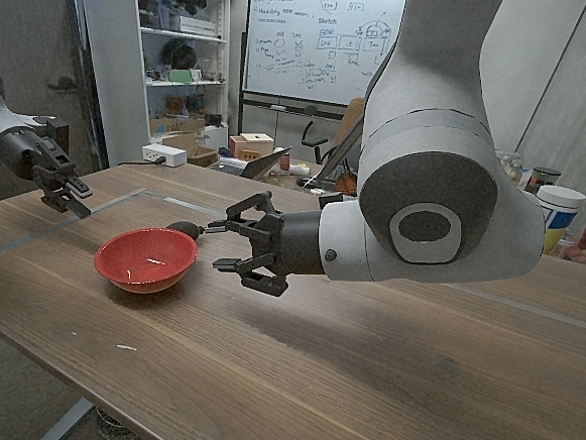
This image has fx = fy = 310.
The scene depth at the white box at pixel 159,150 is one hundred two centimetres.
The red bowl at pixel 117,257 appears at a camera distance of fifty-one centimetres.
The distance from the camera to pixel 230,211 is thirty-eight centimetres.
The red bowl at pixel 117,257 lies at a distance from pixel 69,303 of about ten centimetres.
The scene depth at pixel 408,362 is forty-five centimetres.
When pixel 69,271 and pixel 397,254 are compared by distance to the camera, the closer is pixel 397,254.
Measured in 3D, the distance from pixel 408,362 to the white box at pixel 159,150 is ninety-five centimetres.
